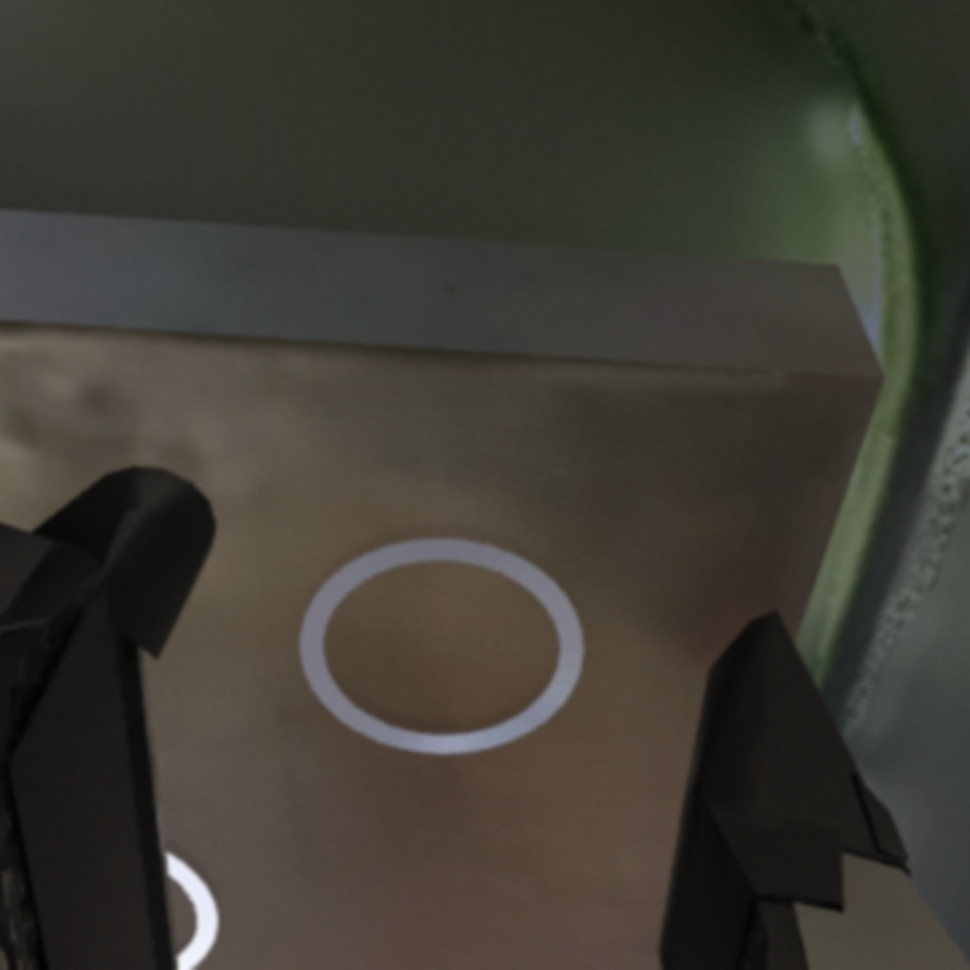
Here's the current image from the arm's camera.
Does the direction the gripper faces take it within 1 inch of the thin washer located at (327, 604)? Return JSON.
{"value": true}
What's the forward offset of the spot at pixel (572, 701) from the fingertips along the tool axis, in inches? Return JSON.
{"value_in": 0.3}
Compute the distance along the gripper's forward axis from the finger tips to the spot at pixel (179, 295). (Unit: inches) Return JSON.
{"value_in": 0.6}
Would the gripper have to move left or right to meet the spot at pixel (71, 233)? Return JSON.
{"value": "left"}
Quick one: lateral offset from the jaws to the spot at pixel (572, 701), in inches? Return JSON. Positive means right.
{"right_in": 0.5}
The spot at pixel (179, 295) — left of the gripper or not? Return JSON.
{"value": true}
